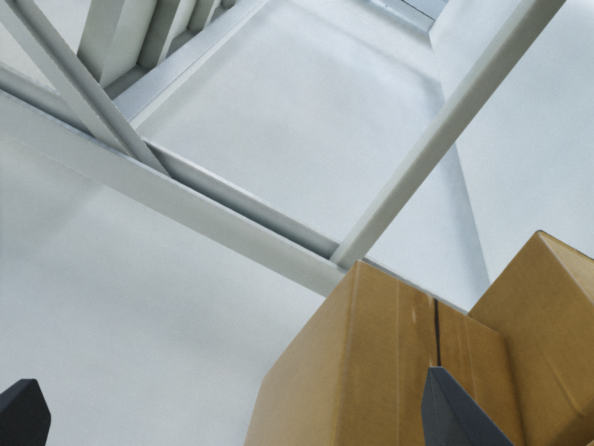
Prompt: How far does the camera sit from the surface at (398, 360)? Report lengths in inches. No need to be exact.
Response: 10 inches

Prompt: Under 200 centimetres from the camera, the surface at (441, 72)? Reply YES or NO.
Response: YES

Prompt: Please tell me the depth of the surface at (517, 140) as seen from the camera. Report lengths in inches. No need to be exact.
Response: 30 inches

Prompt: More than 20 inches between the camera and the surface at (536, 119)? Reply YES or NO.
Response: YES

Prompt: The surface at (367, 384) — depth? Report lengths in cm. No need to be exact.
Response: 24 centimetres

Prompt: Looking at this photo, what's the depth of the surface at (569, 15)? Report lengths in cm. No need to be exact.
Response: 79 centimetres

